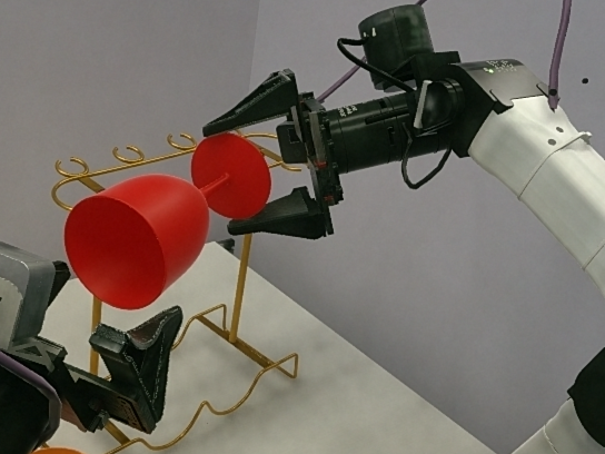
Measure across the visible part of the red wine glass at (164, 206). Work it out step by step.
Physical span ~ 6.9 cm
Edge pixels: (149, 174), (193, 263)
Span in the image = sqrt((193 - 149)**2 + (263 - 174)**2) = 99 px
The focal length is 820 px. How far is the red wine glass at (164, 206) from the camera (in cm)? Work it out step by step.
Depth = focal length * physical span / span in the image = 820 * 6.9 / 99 = 57.2 cm
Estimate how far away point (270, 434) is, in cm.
102.7
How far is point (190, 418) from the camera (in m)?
1.036
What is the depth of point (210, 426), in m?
1.028
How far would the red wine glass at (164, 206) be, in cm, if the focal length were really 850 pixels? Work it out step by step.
Depth = focal length * physical span / span in the image = 850 * 6.9 / 99 = 59.2 cm
